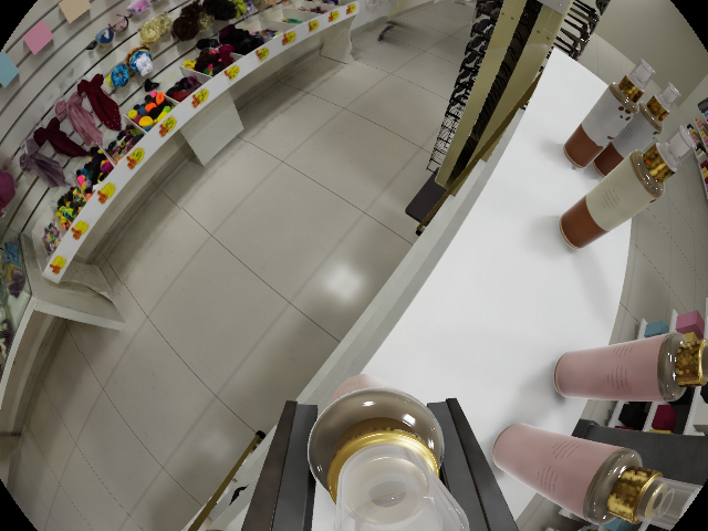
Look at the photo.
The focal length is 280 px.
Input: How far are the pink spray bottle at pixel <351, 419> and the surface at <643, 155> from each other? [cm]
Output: approx 25.6 cm
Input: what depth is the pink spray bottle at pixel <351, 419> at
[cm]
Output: 7.2 cm from the camera.
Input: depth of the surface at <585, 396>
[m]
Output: It's 0.149 m away.
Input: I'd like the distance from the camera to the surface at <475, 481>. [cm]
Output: Maybe 6.0 cm.
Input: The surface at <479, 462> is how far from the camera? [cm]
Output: The surface at <479, 462> sits about 6.6 cm away.
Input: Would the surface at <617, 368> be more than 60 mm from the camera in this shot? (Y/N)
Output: Y.
